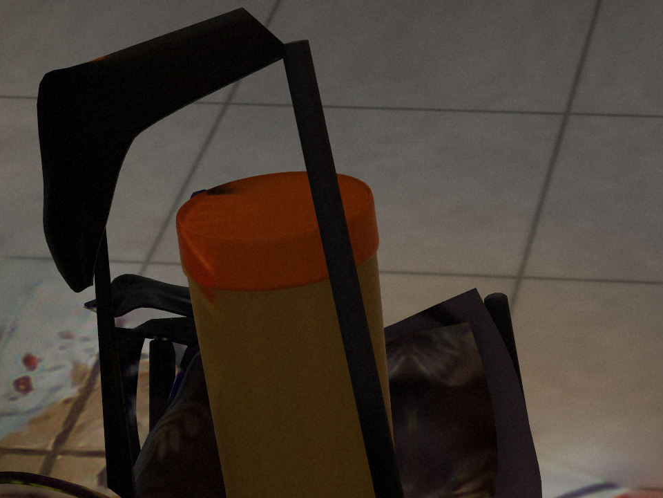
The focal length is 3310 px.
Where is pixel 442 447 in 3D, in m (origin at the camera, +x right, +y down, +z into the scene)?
(0.069, 0.124, 2.062)

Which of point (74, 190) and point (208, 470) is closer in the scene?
point (74, 190)

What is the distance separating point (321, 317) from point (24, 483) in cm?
71.9

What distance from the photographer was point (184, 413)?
6.688ft

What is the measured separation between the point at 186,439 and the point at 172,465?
0.065 feet

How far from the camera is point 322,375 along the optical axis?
189.5cm

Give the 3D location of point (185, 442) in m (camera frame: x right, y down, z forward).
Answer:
(-0.089, 0.118, 2.020)

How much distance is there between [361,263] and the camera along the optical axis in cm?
189.1

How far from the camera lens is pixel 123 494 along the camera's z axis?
5.959 ft

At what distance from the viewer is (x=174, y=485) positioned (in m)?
1.994

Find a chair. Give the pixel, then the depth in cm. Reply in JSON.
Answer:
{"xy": [75, 180], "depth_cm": 173.1}

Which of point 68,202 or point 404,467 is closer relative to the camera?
point 68,202

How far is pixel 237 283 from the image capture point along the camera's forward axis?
187.3 cm

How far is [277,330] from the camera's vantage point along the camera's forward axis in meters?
1.881

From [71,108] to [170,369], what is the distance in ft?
1.313

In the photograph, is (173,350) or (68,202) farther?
(173,350)

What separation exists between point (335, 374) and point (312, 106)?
0.626ft

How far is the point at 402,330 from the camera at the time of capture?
6.954 feet
